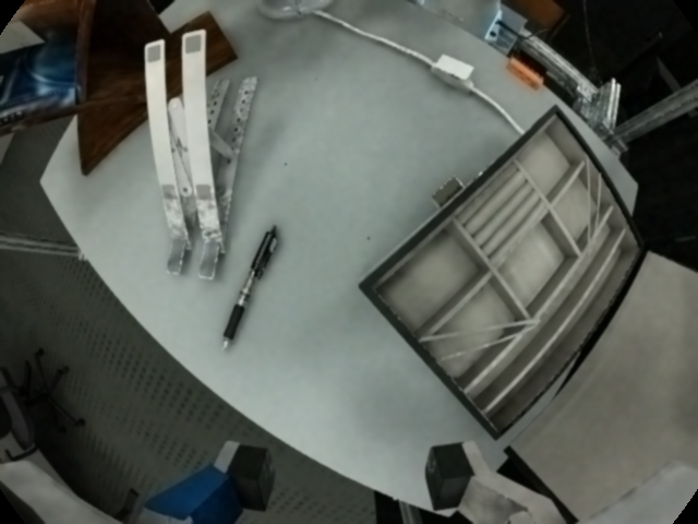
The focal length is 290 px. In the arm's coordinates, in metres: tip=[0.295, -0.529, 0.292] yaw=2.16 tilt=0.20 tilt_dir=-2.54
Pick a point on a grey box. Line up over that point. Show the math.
Grey box: at (576, 248)
Where the gripper would land: (349, 335)
Offset right in the image ≈ 0.197 m
Offset up in the image ≈ 0.085 m
Image right, in the arm's axes = (cos(yaw), sin(yaw)) = (cos(2.16), sin(2.16)) = (-0.556, 0.831)
Image up, in the arm's axes = (-sin(yaw), cos(yaw)) = (-0.831, -0.556)
Move = offset right × image right + offset up × image up = 0.197 × (-0.556, 0.831) + 0.085 × (-0.831, -0.556) = (-0.180, 0.116) m
Target = tip + move = (0.295, -0.529) + (-0.180, 0.116) = (0.115, -0.413) m
Distance to move = √((-0.180)² + 0.116²) = 0.214 m
Lined up before moving (within 0.02 m)? 0.214 ≥ 0.02, so no
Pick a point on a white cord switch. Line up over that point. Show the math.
White cord switch: at (449, 71)
Where the gripper would land: (349, 335)
Offset right in the image ≈ 0.120 m
Offset up in the image ≈ 0.308 m
Image right, in the arm's axes = (cos(yaw), sin(yaw)) = (cos(2.16), sin(2.16)) = (-0.556, 0.831)
Image up, in the arm's axes = (-sin(yaw), cos(yaw)) = (-0.831, -0.556)
Move = offset right × image right + offset up × image up = 0.120 × (-0.556, 0.831) + 0.308 × (-0.831, -0.556) = (-0.323, -0.072) m
Target = tip + move = (0.295, -0.529) + (-0.323, -0.072) = (-0.028, -0.601) m
Distance to move = √((-0.323)² + (-0.072)²) = 0.331 m
Lined up before moving (within 0.02 m)? 0.331 ≥ 0.02, so no
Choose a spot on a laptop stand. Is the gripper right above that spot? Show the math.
Laptop stand: at (194, 177)
Where the gripper would land: (349, 335)
Offset right in the image ≈ -0.150 m
Offset up in the image ≈ 0.155 m
Image right, in the arm's axes = (cos(yaw), sin(yaw)) = (cos(2.16), sin(2.16)) = (-0.556, 0.831)
Image up, in the arm's axes = (-sin(yaw), cos(yaw)) = (-0.831, -0.556)
Move = offset right × image right + offset up × image up = -0.150 × (-0.556, 0.831) + 0.155 × (-0.831, -0.556) = (-0.045, -0.211) m
Target = tip + move = (0.295, -0.529) + (-0.045, -0.211) = (0.250, -0.740) m
Distance to move = √((-0.045)² + (-0.211)²) = 0.216 m
Lined up (within 0.02 m)? 0.216 ≥ 0.02, so no
